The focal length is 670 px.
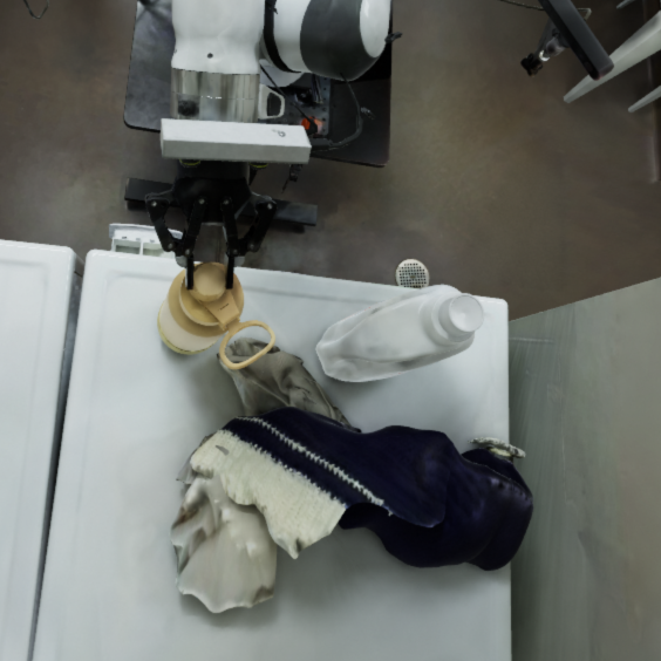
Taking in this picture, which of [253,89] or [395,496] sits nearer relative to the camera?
[253,89]

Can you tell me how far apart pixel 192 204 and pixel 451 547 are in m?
0.588

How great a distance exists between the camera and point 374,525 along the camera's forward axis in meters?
0.978

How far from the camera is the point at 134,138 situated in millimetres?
2134

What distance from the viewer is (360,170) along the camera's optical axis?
7.758ft

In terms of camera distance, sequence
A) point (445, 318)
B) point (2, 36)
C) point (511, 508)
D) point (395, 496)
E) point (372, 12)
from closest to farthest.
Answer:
point (372, 12) < point (445, 318) < point (395, 496) < point (511, 508) < point (2, 36)

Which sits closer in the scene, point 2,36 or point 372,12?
point 372,12

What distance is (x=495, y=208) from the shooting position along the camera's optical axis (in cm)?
250.9

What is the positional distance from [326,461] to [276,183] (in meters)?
1.552

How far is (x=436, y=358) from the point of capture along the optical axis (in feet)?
2.806

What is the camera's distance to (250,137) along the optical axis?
1.930 ft

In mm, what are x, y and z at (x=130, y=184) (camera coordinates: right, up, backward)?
(-621, 453, -2037)

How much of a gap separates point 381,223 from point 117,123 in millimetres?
951

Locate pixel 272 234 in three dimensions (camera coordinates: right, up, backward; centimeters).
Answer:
(-19.5, 32.0, -223.0)

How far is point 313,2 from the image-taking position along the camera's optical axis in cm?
61.1

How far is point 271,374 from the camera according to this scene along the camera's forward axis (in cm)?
96.2

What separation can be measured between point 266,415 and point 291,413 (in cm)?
3.3
